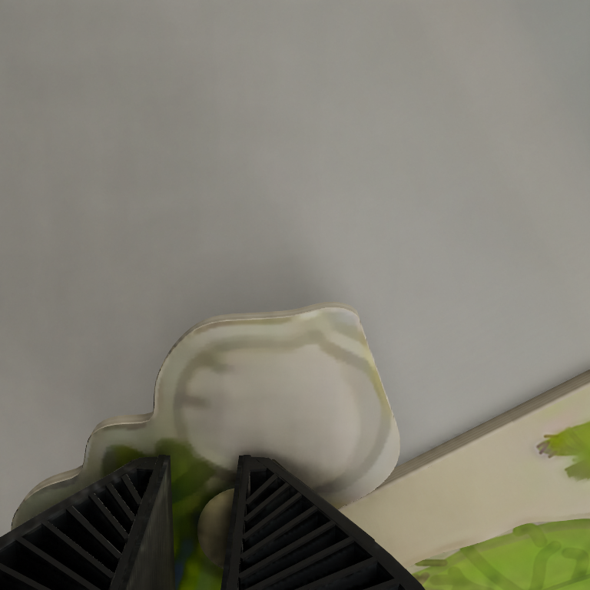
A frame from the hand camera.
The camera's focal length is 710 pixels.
The range from the camera to pixel <297, 356> is 4 inches.
Pixel <187, 365> is at a depth of 4 inches.
Along the camera's viewing axis, pixel <197, 384> is 4 inches out.
Between pixel <503, 438> and pixel <268, 465>, the one that comes first in depth is pixel <268, 465>.
In this image, the depth of pixel <533, 575> is roughly 6 inches.
The distance between the lens and pixel <263, 373> is 4 inches.
As the crow flies, pixel <263, 373> to pixel <503, 438> is 3 inches.
The estimated distance from pixel <197, 384> to pixel <533, 575> is 4 inches.
